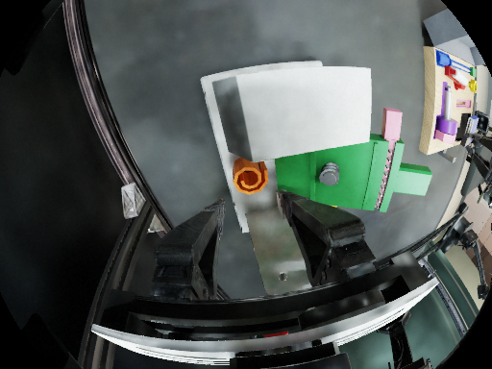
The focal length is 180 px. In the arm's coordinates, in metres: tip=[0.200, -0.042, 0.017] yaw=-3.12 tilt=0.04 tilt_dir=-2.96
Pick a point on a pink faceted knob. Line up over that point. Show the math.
Pink faceted knob: at (441, 136)
Spot straight below the gripper: (245, 169)
Offset right in the picture ≈ 0.316 m
Offset up in the picture ≈ 0.035 m
Picture right, in the arm's axes = (cos(yaw), sin(yaw)) = (cos(-3.12), sin(-3.12)) = (-1.000, -0.022)
Picture up, in the arm's axes = (-sin(yaw), cos(yaw)) = (0.022, -1.000)
Move = offset right × picture right + offset up × picture up = 0.316 × (-1.000, -0.022) + 0.035 × (0.022, -1.000) = (-0.315, -0.042) m
Target = tip + move = (0.200, -0.042) + (-0.315, -0.042) = (-0.115, -0.084) m
Length of the move = √((-0.315)² + (-0.042)²) = 0.318 m
Lined up before moving (within 0.02 m)? 0.318 ≥ 0.02, so no
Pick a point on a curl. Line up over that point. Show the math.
Curl: at (258, 182)
Spot straight below the gripper: (245, 169)
Offset right in the picture ≈ 0.010 m
Offset up in the picture ≈ -0.001 m
Picture right, in the arm's axes = (cos(yaw), sin(yaw)) = (cos(-3.12), sin(-3.12)) = (-1.000, -0.022)
Picture up, in the arm's axes = (-sin(yaw), cos(yaw)) = (0.022, -1.000)
Move = offset right × picture right + offset up × picture up = 0.010 × (-1.000, -0.022) + (-0.001) × (0.022, -1.000) = (-0.010, 0.001) m
Target = tip + move = (0.200, -0.042) + (-0.010, 0.001) = (0.190, -0.041) m
Length of the move = √((-0.010)² + 0.001²) = 0.010 m
Lined up before moving (within 0.02 m)? 0.010 < 0.02, so yes
